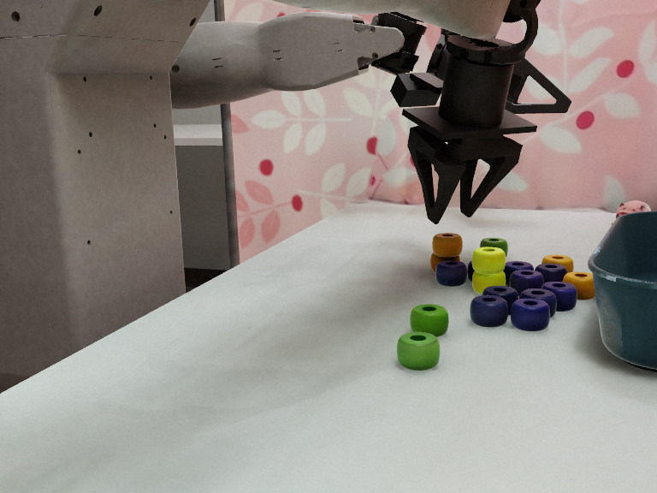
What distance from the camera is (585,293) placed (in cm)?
59.9

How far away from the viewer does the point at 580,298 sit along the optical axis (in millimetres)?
602

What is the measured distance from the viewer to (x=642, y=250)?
63.4 cm

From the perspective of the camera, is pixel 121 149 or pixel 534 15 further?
pixel 121 149

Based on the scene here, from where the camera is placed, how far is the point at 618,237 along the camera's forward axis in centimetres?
59.4

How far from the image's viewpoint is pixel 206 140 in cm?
238.2

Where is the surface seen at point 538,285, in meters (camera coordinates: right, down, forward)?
(0.177, 0.033, 0.611)

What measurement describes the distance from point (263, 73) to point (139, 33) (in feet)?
0.908

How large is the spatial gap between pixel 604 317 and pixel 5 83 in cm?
47.8

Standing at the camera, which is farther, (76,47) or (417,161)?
(417,161)

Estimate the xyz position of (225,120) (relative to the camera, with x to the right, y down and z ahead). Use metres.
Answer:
(-0.162, -0.199, 1.141)

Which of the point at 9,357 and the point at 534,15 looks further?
the point at 9,357

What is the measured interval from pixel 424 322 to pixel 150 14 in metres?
0.348

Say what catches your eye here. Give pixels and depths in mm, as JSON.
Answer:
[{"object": "green bead", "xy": [423, 313], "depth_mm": 526}, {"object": "yellow bead", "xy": [488, 257], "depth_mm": 616}, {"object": "purple bead", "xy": [523, 316], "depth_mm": 532}]

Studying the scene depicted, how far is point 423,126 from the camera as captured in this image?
2.061 feet

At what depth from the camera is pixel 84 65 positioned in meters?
0.586

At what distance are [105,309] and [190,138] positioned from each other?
1827 millimetres

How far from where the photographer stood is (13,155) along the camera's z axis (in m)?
0.584
